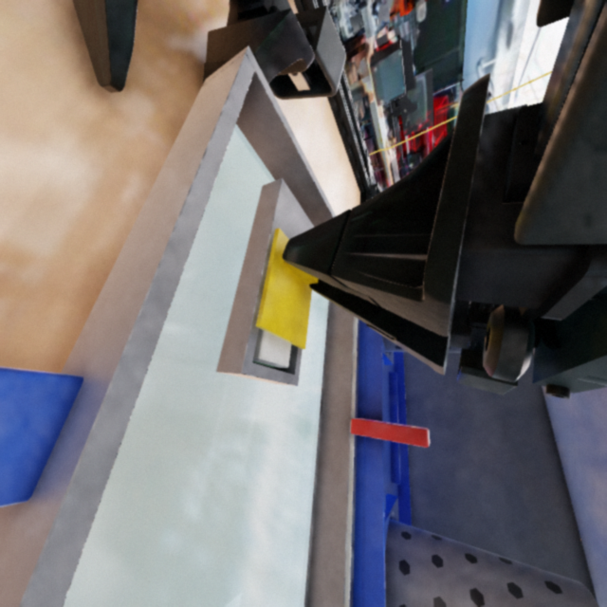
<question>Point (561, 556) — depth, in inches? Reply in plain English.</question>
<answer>Seen from the camera, point (561, 556) lies at a depth of 7.6 inches.</answer>
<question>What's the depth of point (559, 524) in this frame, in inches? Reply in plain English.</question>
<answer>The scene depth at point (559, 524) is 7.8 inches.</answer>
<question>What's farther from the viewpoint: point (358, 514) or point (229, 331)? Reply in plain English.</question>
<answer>Comparing point (229, 331) and point (358, 514), the more distant object is point (358, 514).</answer>
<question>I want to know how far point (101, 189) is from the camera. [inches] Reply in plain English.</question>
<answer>Along the camera's viewing axis, point (101, 189) is 3.5 inches out.</answer>
